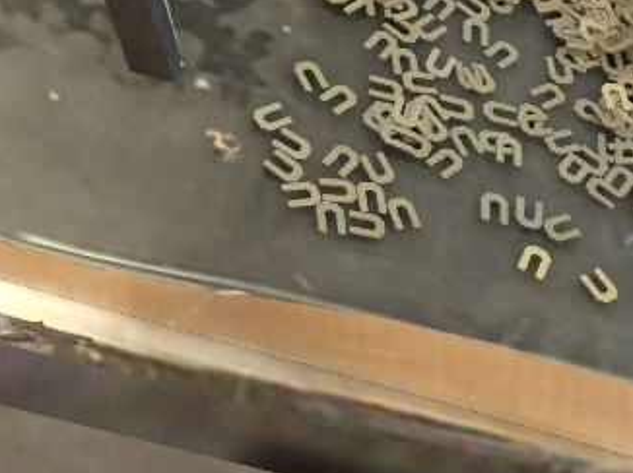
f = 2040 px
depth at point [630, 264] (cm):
66
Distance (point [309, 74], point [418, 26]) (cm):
5
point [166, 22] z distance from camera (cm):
57
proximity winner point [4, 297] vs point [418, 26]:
point [4, 297]
